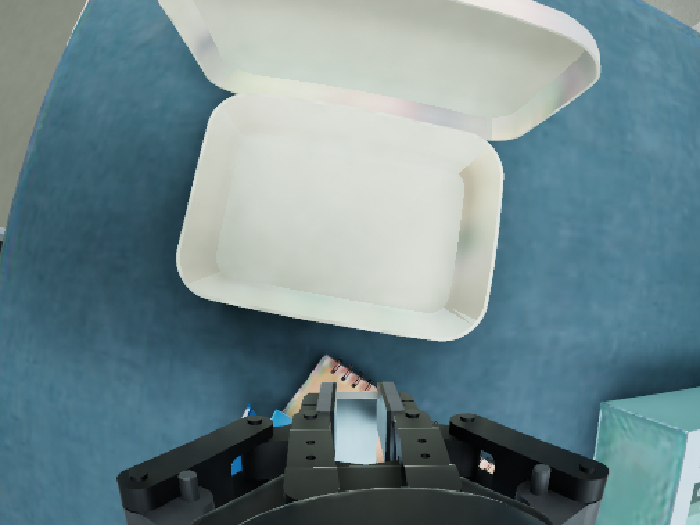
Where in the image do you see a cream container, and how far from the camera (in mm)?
[370, 94], 252 mm

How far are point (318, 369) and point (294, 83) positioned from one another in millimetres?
177

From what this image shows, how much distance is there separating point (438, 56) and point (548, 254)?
0.161 meters

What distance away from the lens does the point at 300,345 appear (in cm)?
27.6

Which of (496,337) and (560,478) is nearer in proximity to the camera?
(560,478)

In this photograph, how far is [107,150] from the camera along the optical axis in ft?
0.916

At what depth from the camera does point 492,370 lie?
281 millimetres

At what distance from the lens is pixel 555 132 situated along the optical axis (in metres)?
0.296

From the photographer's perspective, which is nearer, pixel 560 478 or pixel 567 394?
pixel 560 478

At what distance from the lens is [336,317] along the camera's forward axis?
246mm

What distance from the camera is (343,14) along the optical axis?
7.12 inches

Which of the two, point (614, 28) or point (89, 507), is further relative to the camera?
point (614, 28)

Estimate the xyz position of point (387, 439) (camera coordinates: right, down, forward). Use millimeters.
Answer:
(14, 64, 150)

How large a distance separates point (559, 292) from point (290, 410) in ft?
0.657

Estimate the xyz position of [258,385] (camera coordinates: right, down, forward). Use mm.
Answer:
(-59, 80, 273)

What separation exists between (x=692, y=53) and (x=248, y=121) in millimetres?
430

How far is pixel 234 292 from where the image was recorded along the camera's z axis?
252mm

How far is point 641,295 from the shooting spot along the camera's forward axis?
0.291m
